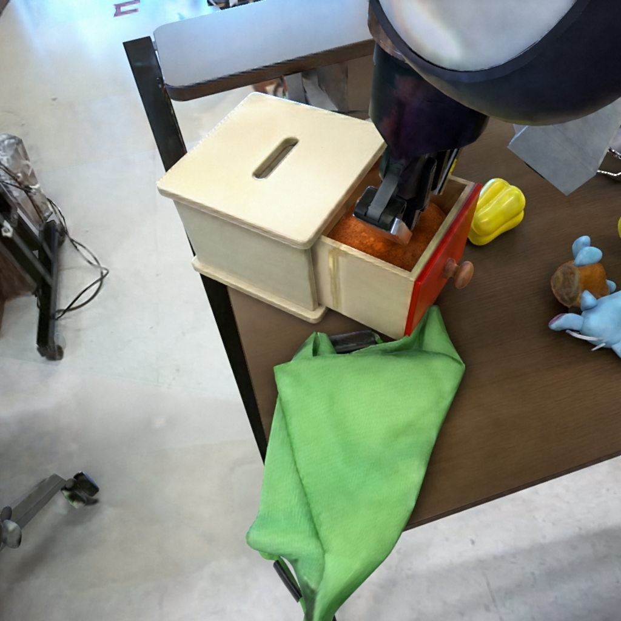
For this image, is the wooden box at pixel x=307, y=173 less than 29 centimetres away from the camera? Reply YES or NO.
NO
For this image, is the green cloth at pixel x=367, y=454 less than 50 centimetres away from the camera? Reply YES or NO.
YES
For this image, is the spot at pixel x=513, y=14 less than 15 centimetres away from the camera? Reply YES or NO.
YES
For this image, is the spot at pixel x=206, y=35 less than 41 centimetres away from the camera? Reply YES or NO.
NO
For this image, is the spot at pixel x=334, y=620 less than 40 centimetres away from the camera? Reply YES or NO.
NO
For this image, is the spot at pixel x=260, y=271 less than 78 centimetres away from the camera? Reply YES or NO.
YES
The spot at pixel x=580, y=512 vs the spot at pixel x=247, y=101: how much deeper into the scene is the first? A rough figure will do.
approximately 51 centimetres
